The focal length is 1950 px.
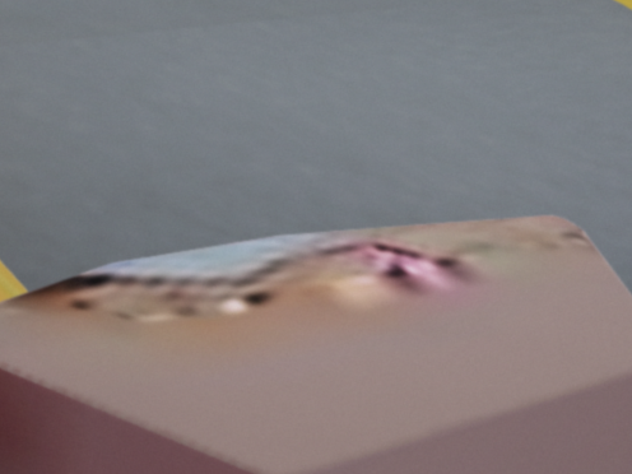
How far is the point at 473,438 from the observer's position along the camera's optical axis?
0.742m

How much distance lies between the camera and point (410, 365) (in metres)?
0.767

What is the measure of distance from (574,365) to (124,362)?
0.610 feet

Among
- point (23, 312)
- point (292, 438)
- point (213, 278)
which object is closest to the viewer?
point (292, 438)

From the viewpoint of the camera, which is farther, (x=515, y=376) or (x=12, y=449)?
(x=515, y=376)

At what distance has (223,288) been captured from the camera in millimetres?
798

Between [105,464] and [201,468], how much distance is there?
4.1 centimetres

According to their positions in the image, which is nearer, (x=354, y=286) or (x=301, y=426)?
(x=301, y=426)

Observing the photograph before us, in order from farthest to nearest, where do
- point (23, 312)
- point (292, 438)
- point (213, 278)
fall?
point (213, 278) → point (23, 312) → point (292, 438)

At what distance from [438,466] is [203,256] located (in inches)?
5.87

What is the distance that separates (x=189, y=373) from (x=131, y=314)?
0.047 meters

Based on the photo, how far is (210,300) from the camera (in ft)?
2.584

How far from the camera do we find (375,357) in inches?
30.23

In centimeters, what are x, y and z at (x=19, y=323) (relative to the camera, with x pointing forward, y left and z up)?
(74.5, 11.3, -3.3)

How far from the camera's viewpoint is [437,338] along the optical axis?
791 mm

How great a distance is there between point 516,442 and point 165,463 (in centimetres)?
14.7

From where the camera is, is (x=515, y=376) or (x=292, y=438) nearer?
(x=292, y=438)

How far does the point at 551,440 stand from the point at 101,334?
0.602ft

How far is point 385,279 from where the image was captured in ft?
2.724

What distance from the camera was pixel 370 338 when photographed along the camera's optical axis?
781 millimetres

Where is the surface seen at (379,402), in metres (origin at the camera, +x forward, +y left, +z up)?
(0.737, -0.024, -0.062)

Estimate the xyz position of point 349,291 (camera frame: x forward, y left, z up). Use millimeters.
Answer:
(815, -14, -23)

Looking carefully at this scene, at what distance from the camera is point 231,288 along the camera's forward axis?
0.799m
